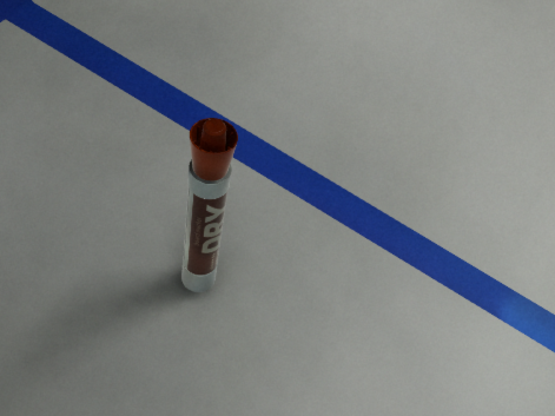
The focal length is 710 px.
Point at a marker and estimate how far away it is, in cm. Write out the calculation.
Pixel: (209, 236)
Edge pixels: (185, 224), (222, 229)
Apparent size = sqrt((222 - 185)^2 + (229 - 224)^2) = 37 px
Actual size: about 1.7 cm
Depth = focal length * actual size / apparent size = 710 * 1.7 / 37 = 32.6 cm
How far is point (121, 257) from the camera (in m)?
0.373
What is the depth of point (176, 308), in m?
0.364
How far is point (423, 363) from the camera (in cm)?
37.7
